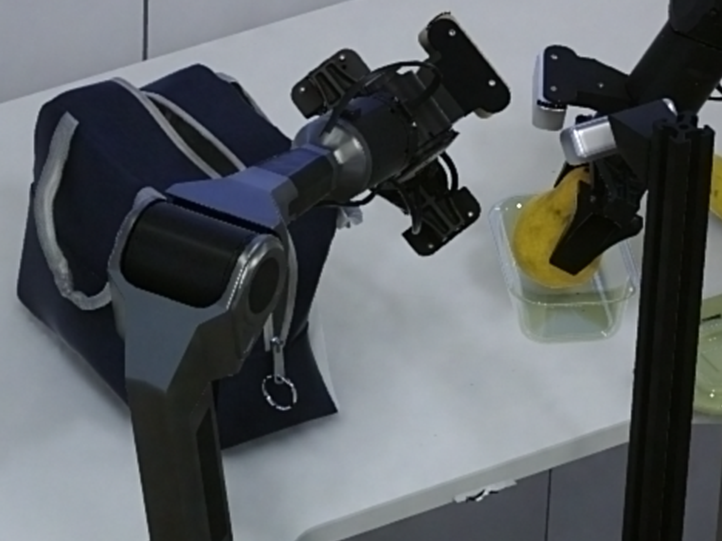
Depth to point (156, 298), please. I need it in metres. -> Approximately 3.83 m
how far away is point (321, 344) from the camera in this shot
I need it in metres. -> Approximately 4.42 m
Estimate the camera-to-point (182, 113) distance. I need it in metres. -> Approximately 4.37 m
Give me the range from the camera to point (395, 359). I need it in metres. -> Approximately 4.49 m
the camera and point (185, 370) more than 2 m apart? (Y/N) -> Y
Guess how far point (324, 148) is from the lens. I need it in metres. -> Approximately 3.96 m
